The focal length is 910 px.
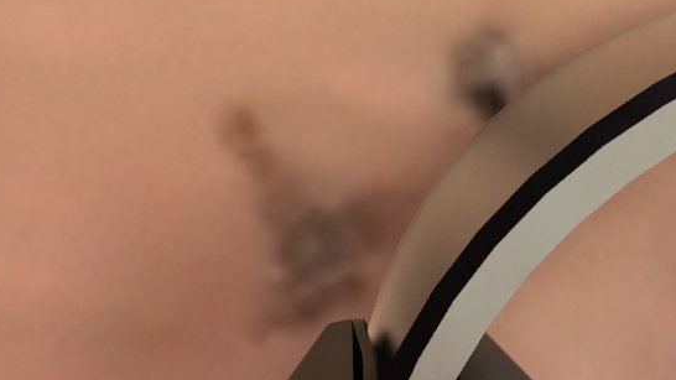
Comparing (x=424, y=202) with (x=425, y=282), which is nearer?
(x=425, y=282)

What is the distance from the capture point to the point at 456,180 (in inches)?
3.07

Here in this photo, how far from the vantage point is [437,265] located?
0.205 ft

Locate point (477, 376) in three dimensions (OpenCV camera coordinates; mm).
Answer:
(10, 14, 66)

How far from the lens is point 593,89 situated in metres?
0.065

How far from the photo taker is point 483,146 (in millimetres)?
78

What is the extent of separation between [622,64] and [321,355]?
32mm

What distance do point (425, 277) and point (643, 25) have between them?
0.112ft

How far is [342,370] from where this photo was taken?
6.6cm

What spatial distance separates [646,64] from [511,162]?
11mm

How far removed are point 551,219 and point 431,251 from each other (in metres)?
0.013

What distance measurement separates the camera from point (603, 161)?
56 millimetres

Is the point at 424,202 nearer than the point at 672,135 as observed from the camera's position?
No

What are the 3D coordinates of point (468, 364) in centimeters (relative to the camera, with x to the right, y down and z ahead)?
(1.0, 1.3, 6.9)

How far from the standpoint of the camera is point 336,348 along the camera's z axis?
0.072 m

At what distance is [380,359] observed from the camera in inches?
2.62

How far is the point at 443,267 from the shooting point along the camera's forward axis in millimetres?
60

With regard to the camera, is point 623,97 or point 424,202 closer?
point 623,97

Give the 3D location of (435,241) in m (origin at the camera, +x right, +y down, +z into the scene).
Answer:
(0.007, 0.004, 0.069)
